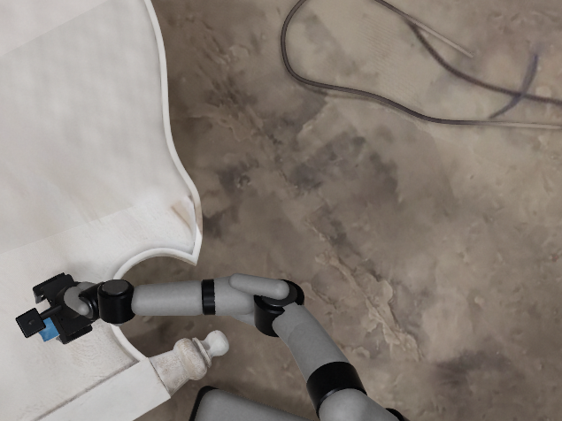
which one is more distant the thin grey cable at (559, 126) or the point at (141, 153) thin grey cable at (559, 126)
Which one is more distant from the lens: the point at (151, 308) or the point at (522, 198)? point at (522, 198)
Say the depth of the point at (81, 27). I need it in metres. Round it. 2.8
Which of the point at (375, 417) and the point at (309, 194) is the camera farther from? point at (309, 194)
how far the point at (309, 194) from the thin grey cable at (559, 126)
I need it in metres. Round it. 0.7
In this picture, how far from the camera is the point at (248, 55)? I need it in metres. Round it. 3.7
